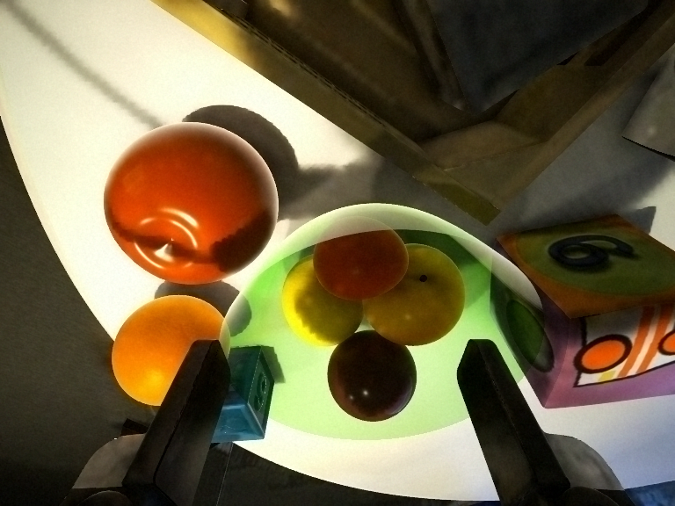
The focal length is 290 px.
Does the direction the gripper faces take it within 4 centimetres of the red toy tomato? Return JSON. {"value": false}
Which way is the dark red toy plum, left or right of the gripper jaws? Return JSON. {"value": "right"}
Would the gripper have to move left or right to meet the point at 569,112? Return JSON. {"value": "right"}
